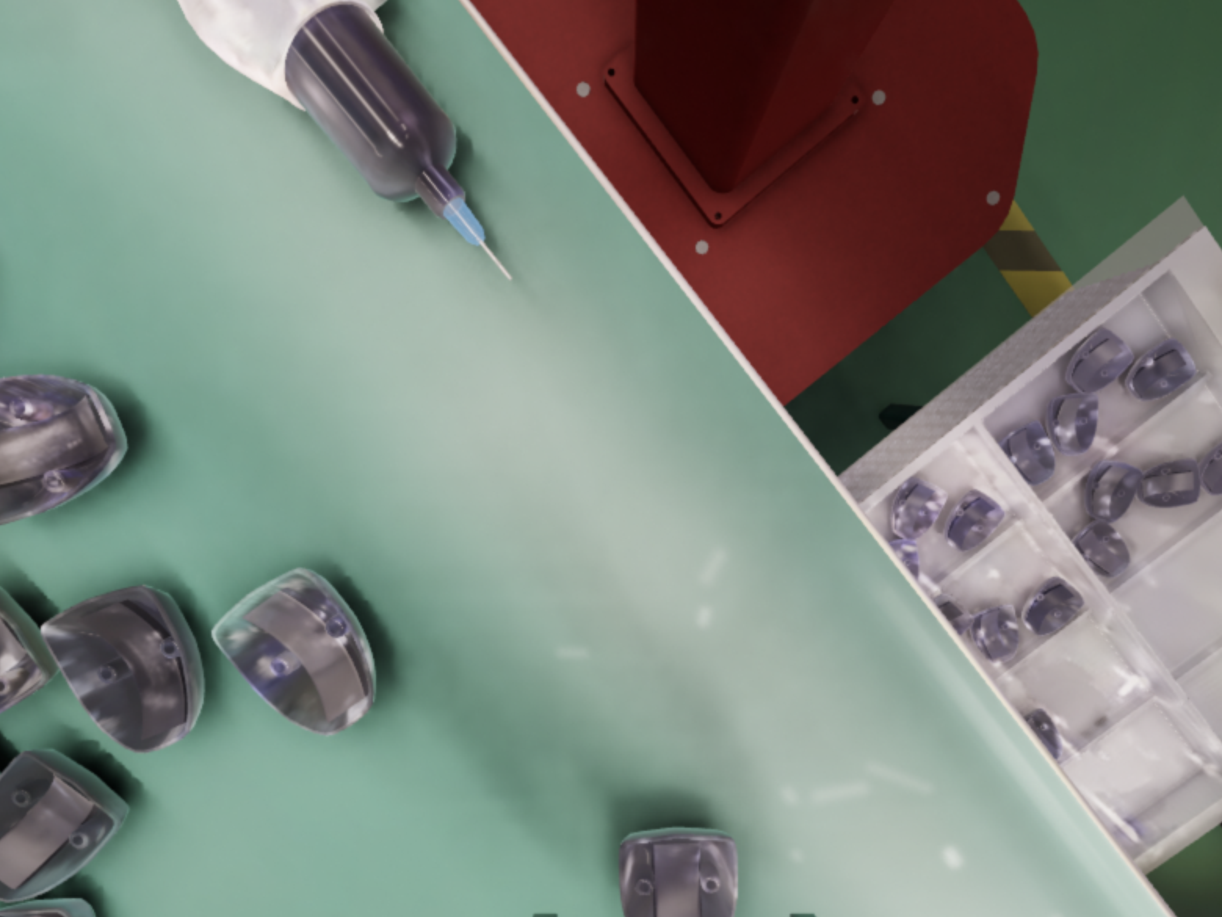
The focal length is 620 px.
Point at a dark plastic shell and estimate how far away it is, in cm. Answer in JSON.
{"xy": [660, 891], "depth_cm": 19.1}
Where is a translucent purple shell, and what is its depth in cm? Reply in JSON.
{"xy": [976, 516], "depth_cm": 47.1}
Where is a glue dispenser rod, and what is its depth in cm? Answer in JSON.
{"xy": [381, 123], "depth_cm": 14.1}
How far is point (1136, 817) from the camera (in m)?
0.512
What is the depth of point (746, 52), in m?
0.383
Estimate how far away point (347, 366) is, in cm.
17.4
